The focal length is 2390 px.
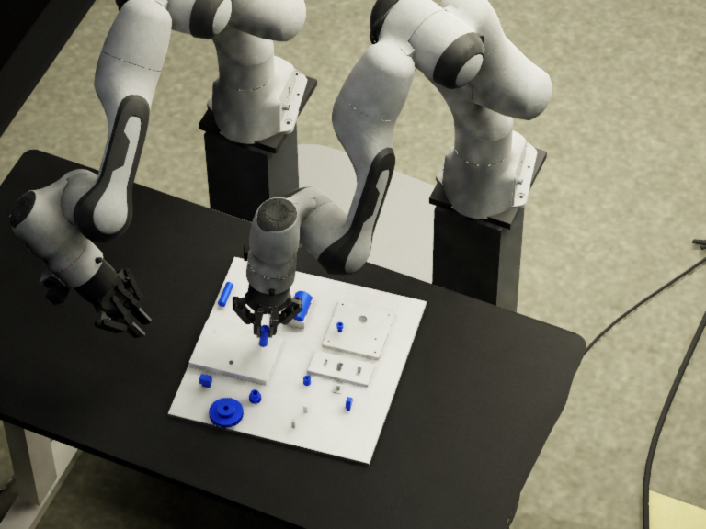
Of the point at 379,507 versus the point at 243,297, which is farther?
the point at 243,297

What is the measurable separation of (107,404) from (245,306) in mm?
314

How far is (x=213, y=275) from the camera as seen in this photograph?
15.034ft

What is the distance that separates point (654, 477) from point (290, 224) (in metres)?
1.45

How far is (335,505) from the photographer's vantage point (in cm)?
425.7

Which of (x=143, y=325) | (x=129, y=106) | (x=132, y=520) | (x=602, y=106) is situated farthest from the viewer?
(x=602, y=106)

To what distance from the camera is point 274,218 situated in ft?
13.63

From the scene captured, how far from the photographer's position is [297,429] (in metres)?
4.35

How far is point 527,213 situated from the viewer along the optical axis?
572.4cm

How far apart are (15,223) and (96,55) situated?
194.6cm

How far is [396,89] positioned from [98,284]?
649 mm

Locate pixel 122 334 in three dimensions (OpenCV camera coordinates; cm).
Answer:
(-43.3, 13.2, 449.7)

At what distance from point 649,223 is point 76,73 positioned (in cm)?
148.7

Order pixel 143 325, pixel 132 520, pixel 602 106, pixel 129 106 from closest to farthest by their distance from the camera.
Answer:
1. pixel 129 106
2. pixel 143 325
3. pixel 132 520
4. pixel 602 106

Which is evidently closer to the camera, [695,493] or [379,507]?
[379,507]

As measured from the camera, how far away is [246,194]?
4.90m

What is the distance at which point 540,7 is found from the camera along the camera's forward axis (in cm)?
615.1

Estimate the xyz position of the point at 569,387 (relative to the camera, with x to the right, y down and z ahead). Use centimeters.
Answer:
(39.9, 22.6, 441.3)

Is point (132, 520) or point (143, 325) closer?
point (143, 325)

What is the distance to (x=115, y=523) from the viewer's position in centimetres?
518.9

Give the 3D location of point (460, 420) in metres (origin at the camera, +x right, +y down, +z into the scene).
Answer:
(0.196, 0.285, 4.369)

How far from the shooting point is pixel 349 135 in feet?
13.49

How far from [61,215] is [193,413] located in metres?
0.46
